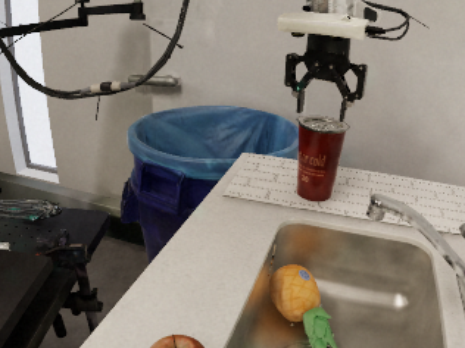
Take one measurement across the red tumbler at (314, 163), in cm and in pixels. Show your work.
Actual span ≈ 7.5 cm
Edge pixels: (297, 161), (338, 167)
Apparent span = √((338 - 297)² + (167 - 161)²) = 41 px
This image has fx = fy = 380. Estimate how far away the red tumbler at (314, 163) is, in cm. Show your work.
Distance = focal length × actual span / apparent span = 380 × 7.5 / 41 = 69.5 cm
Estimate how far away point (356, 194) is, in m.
0.719
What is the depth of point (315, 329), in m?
0.571
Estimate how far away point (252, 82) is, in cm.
145.6
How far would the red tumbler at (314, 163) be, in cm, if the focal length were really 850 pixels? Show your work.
Distance = focal length × actual span / apparent span = 850 × 7.5 / 41 = 155.5 cm
